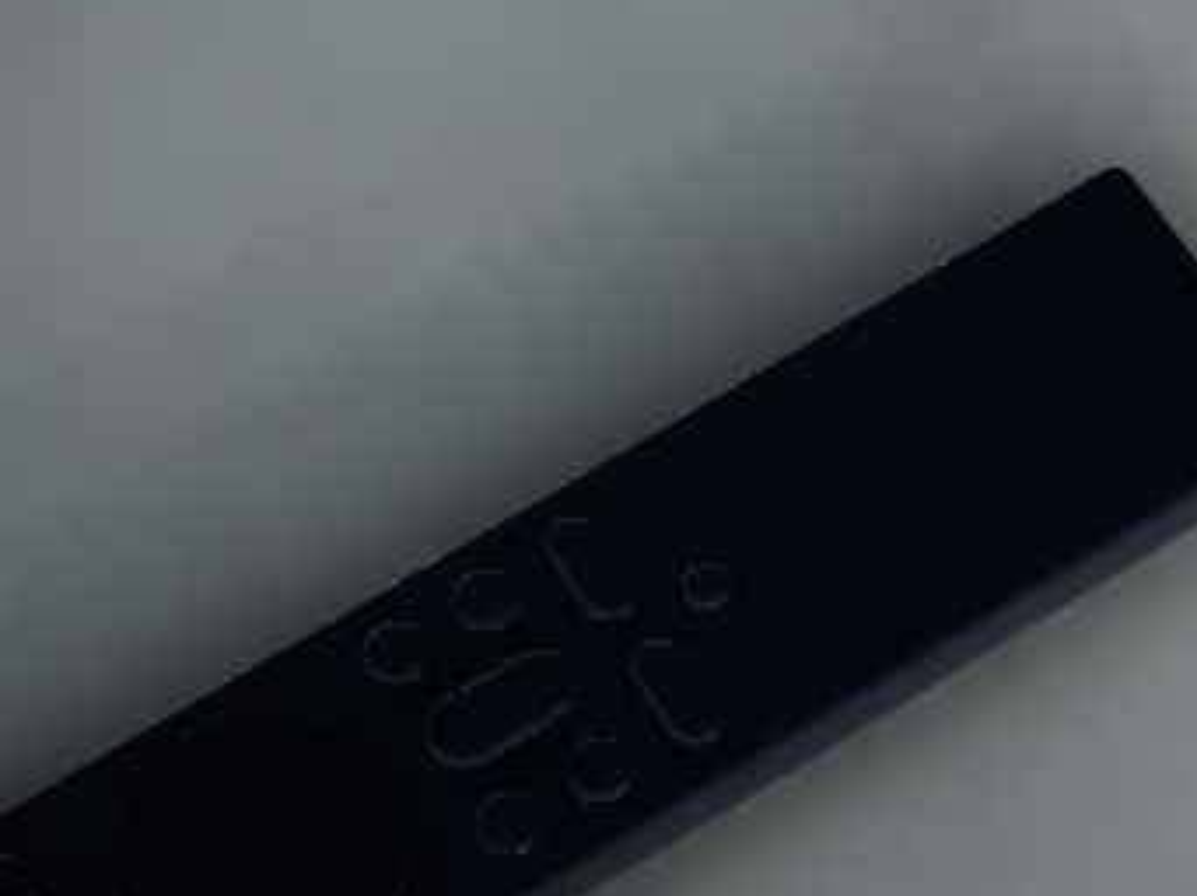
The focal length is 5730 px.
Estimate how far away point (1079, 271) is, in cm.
61.9
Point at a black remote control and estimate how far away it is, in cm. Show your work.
Position in the image: (642, 635)
Edge pixels: (556, 487), (741, 804)
Apparent size = sqrt((741 - 556)^2 + (804 - 487)^2) = 367 px
True size: about 3.9 cm
Depth = focal length * true size / apparent size = 5730 * 3.9 / 367 = 60.9 cm
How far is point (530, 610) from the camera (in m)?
0.600
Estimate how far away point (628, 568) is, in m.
0.602
